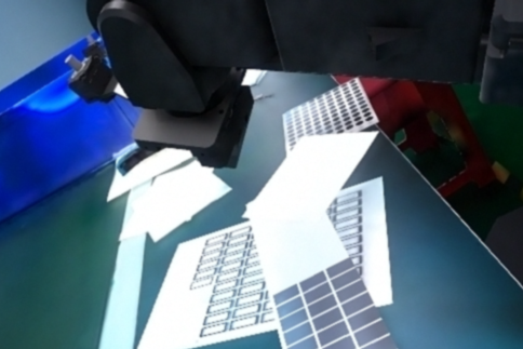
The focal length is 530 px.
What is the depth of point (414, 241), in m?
0.431
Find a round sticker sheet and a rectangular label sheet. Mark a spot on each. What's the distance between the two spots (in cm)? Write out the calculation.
Round sticker sheet: pixel (324, 108), depth ≈ 70.3 cm
Rectangular label sheet: pixel (344, 329), depth ≈ 39.3 cm
Offset across the image ≈ 23.1 cm
Depth offset = 70.3 - 39.3 = 31.0 cm
Total distance = √(offset across the image² + depth offset²) = √(23.1² + 31.0²) = 38.7 cm
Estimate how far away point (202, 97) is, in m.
0.335
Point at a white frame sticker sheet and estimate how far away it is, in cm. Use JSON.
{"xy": [238, 287], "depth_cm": 49.8}
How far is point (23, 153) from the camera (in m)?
0.964
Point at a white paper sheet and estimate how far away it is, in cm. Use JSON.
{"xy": [310, 178], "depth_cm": 58.0}
